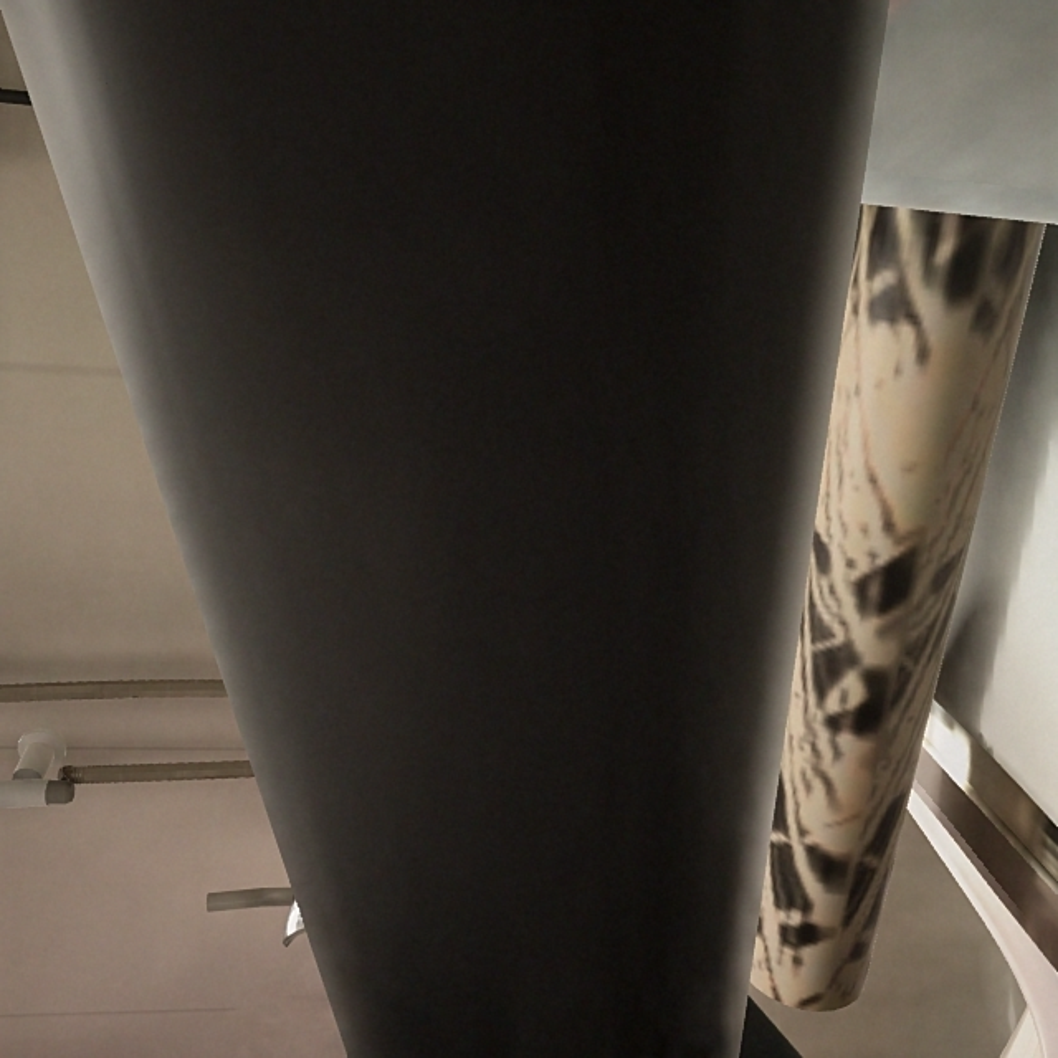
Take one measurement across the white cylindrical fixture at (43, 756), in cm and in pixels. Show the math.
True size ~ 3.4 cm
Endpoints: (18, 752), (62, 760)
Apparent size = sqrt((62 - 18)**2 + (760 - 752)**2) = 45 px
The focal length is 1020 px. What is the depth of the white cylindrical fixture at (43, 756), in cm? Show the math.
Distance from the camera = focal length * true size / apparent size = 1020 * 3.4 / 45 = 77.1 cm
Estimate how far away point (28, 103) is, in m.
0.586
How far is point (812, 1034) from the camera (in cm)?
91.8
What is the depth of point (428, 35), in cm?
2.1
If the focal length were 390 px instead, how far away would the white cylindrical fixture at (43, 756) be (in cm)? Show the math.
Distance from the camera = focal length * true size / apparent size = 390 * 3.4 / 45 = 29.5 cm
